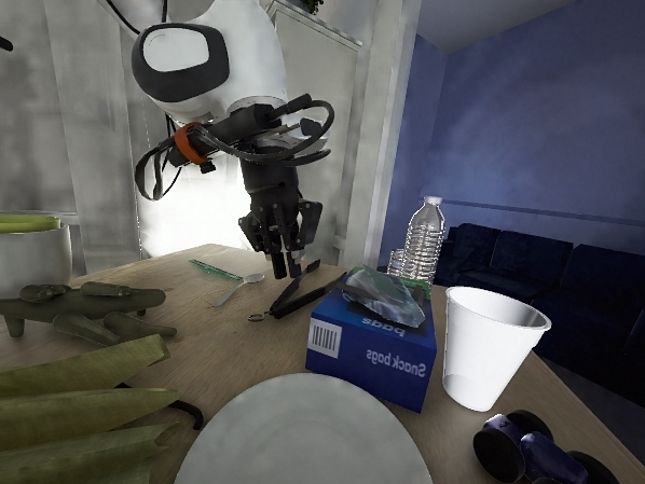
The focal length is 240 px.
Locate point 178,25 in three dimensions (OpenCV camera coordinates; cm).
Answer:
(-15.6, -23.6, 26.5)

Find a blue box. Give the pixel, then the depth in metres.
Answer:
(350, 333), 0.238 metres

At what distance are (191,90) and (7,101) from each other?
3.613 ft

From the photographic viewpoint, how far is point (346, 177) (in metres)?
0.969

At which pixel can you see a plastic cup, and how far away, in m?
[475,333], 0.213 m

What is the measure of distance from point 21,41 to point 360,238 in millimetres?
1311

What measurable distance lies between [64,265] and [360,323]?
40.3cm

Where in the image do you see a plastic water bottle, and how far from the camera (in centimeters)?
[431, 239], 40.4 centimeters

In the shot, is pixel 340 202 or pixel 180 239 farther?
pixel 180 239

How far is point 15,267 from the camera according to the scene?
284 mm

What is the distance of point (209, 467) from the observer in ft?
0.518

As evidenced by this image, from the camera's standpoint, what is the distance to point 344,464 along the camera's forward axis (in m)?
0.173

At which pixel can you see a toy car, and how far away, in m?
[516,447], 0.170 m

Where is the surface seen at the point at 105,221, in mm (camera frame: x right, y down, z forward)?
(-912, -86, 1011)

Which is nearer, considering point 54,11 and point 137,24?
point 137,24

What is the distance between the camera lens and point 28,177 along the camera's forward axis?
88.9 centimetres

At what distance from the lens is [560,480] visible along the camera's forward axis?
15.3 centimetres

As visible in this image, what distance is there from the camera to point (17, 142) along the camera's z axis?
0.858m

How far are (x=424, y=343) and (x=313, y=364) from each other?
0.123m

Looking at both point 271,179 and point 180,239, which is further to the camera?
point 180,239

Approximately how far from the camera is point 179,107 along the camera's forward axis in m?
0.295
